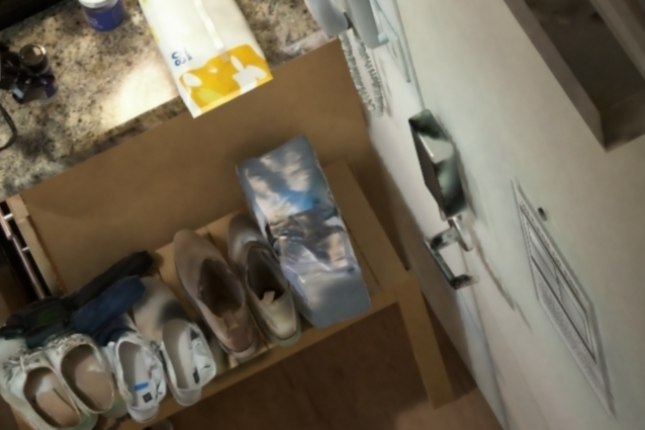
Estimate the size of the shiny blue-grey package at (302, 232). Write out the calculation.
True size ≈ 29.9 cm
Opposite edges: (269, 151), (339, 321)
Size in the image = sqrt((339 - 269)^2 + (321 - 151)^2) = 184 px
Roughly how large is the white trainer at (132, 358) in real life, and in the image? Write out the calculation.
True size ≈ 17.8 cm
Opposite edges: (114, 318), (156, 413)
Size in the image = sqrt((156 - 114)^2 + (413 - 318)^2) = 104 px
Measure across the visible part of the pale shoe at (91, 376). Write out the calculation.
True size ≈ 7.8 cm
Opposite edges: (70, 391), (109, 365)
Size in the image = sqrt((109 - 70)^2 + (391 - 365)^2) = 47 px
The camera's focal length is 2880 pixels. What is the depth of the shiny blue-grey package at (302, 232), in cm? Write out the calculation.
Depth = focal length * true size / size in the image = 2880 * 29.9 / 184 = 468.0 cm
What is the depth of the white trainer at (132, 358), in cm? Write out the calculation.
Depth = focal length * true size / size in the image = 2880 * 17.8 / 104 = 492.9 cm
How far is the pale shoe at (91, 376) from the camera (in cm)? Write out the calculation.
Depth = focal length * true size / size in the image = 2880 * 7.8 / 47 = 478.0 cm
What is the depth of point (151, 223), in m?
4.810
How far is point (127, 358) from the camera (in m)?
4.725
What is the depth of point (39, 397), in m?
4.714
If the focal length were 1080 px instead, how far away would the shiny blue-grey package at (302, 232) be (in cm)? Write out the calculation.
Depth = focal length * true size / size in the image = 1080 * 29.9 / 184 = 175.5 cm
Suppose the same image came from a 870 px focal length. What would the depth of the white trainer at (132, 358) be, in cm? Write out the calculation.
Depth = focal length * true size / size in the image = 870 * 17.8 / 104 = 148.9 cm
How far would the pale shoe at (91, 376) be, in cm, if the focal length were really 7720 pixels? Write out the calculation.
Depth = focal length * true size / size in the image = 7720 * 7.8 / 47 = 1281.2 cm
